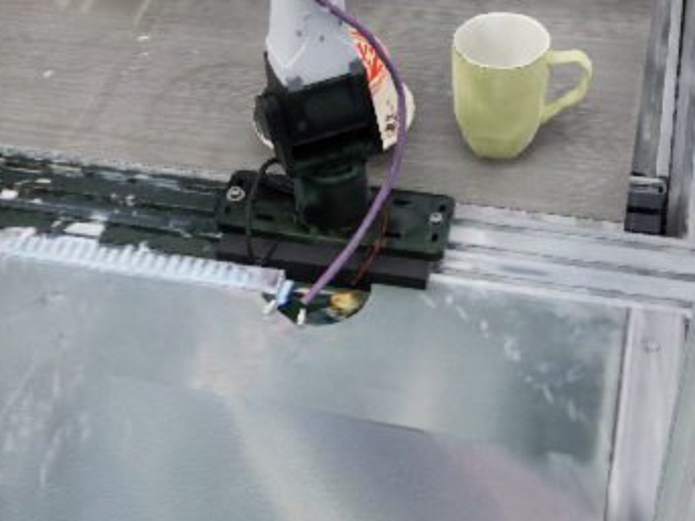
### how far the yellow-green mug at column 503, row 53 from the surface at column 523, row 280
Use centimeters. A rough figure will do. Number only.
22

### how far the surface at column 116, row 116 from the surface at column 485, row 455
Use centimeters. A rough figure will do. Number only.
53

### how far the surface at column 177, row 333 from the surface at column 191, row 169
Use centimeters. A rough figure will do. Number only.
20

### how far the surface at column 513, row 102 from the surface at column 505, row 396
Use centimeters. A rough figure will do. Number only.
27

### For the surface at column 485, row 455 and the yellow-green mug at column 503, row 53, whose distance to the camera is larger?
yellow-green mug at column 503, row 53

